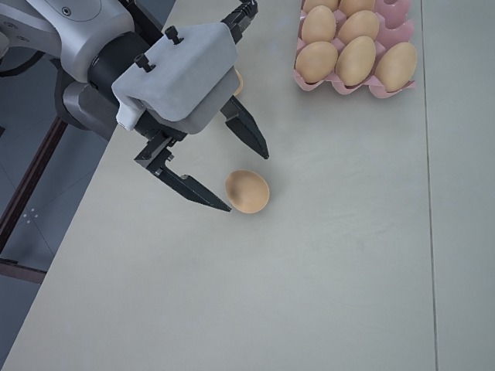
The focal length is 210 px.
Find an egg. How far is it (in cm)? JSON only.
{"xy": [320, 29], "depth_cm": 24.8}
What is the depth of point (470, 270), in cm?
21.6
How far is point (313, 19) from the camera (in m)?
0.248
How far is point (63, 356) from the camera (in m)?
0.203
